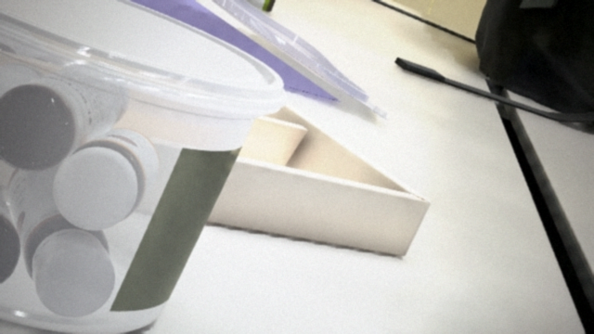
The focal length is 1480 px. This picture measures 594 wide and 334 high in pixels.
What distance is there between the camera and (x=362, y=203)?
592 millimetres

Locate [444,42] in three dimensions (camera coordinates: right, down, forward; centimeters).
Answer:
(15.1, -12.8, 152.3)

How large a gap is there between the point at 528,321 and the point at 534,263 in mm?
109

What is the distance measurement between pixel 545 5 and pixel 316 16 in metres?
0.200

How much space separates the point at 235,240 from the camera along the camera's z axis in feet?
1.805

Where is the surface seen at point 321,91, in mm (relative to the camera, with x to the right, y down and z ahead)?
(15, -47, 927)

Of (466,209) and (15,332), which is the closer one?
(15,332)

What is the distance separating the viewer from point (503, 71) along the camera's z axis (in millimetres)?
1337

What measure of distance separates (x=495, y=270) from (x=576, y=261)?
128 millimetres

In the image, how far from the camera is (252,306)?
486 mm

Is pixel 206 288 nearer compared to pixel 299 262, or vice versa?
pixel 206 288

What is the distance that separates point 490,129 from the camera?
3.498 ft

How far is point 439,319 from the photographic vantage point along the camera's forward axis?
0.554 meters

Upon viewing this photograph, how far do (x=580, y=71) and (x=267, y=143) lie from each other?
0.671 m

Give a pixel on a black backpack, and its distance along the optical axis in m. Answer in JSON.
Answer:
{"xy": [556, 48], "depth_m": 1.286}

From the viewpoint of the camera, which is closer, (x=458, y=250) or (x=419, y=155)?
(x=458, y=250)

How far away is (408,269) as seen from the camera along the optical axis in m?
0.606

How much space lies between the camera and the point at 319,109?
87.7cm
